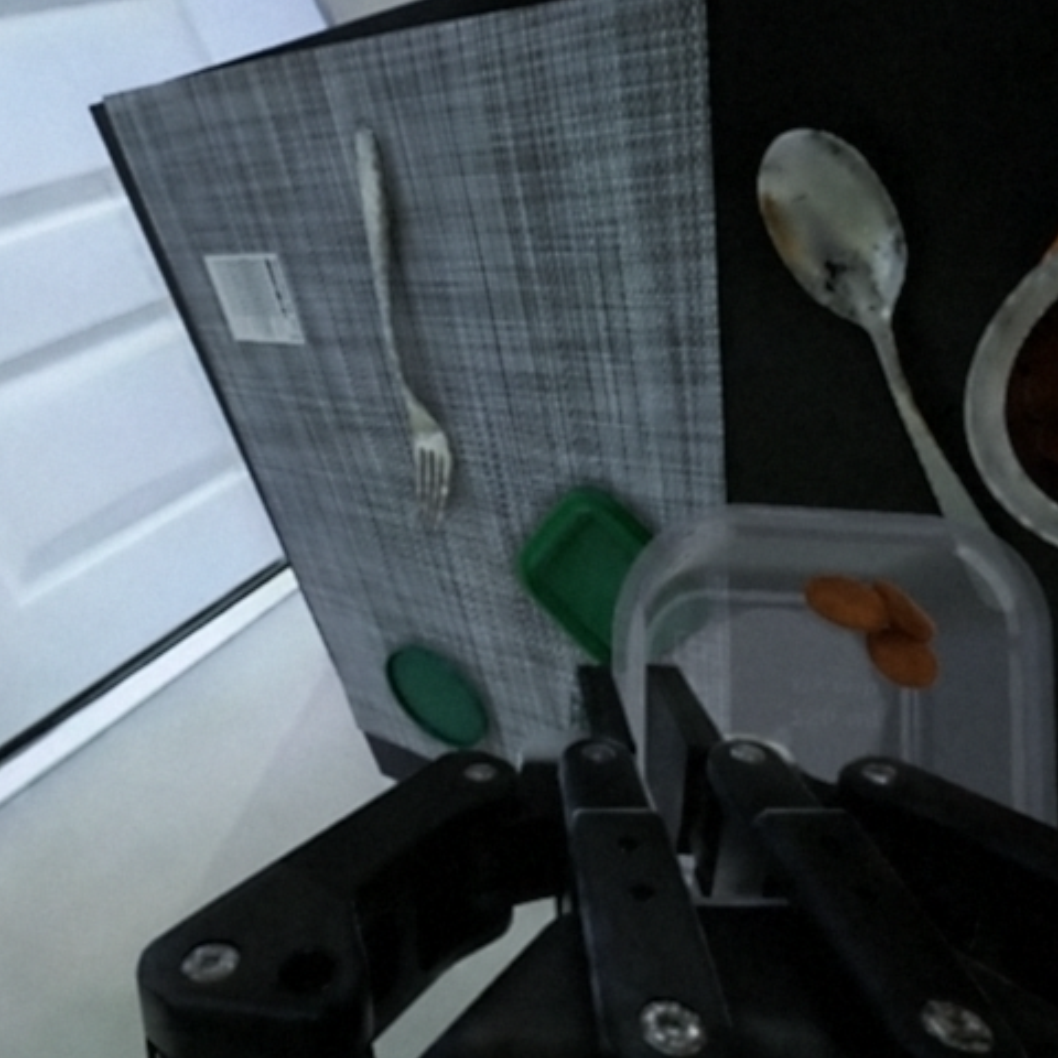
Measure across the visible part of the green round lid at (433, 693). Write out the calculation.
Real span ≈ 8.8 cm
Endpoints: (392, 652), (482, 742)
Apparent span = √((482 − 392)² + (742 − 652)²) = 127 px
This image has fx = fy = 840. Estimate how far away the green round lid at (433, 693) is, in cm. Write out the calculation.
Depth = focal length × real span ÷ apparent span = 840 × 8.8 ÷ 127 = 58.2 cm
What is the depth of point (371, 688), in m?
0.636
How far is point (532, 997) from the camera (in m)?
0.084
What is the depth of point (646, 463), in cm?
35.3
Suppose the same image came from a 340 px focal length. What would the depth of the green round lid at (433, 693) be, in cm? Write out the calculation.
Depth = focal length × real span ÷ apparent span = 340 × 8.8 ÷ 127 = 23.6 cm
